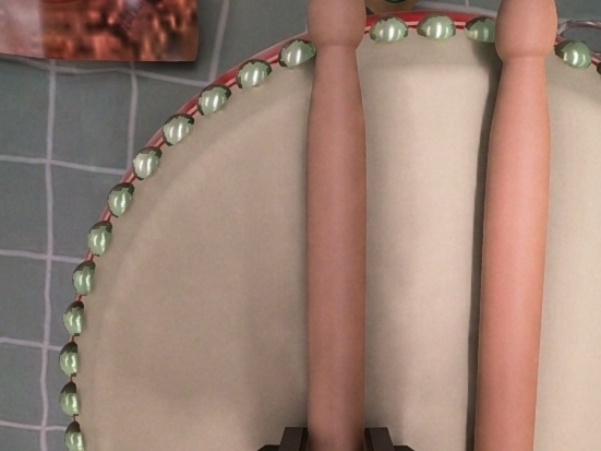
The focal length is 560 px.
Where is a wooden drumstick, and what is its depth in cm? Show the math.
Location: (329, 362)
Endpoints: (306, 251), (366, 251)
Size in pixels = 366 − 306 = 60 px
Real size ≈ 1.5 cm
Distance from the camera = focal length × real size ÷ size in pixels = 560 × 1.5 ÷ 60 = 14.0 cm
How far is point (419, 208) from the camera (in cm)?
14.5
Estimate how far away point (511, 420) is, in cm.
14.0
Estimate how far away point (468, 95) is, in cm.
14.0
